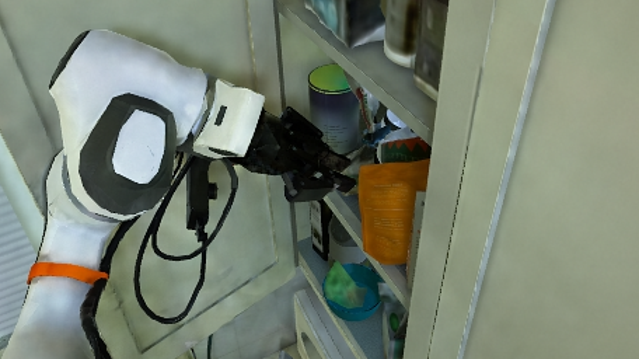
Q1. How far is it from the blue container at (372, 302) over to the green sachet at (337, 292), in millimeters? Format: JSON
A1. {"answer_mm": 78}

Q2. depth from camera for the blue container at (372, 302)
Answer in millimeters. Format: JSON
A2. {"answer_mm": 1093}

Q3. Estimate how far from the lens the green sachet at (337, 292) is. Answer in millimeters. Format: JSON
A3. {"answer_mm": 1067}

Q4. How far away does the surface at (84, 288) sit from the point where this was shot, in millimeters? Format: JSON
A4. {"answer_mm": 536}

Q5. Checking: how far is the surface at (7, 307) from my camera right now, in millimeters? Format: JSON
A5. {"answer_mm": 1036}

Q6. Where along the depth axis is the surface at (73, 46), counting from the camera, in millimeters? Format: JSON
A6. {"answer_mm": 469}

Q7. Depth to the surface at (324, 77), please. Answer in millimeters. Format: JSON
A7. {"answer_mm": 911}

Q8. From the surface at (603, 275), how far is the surface at (324, 77), in millimeters? Format: JSON
A8. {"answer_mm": 599}

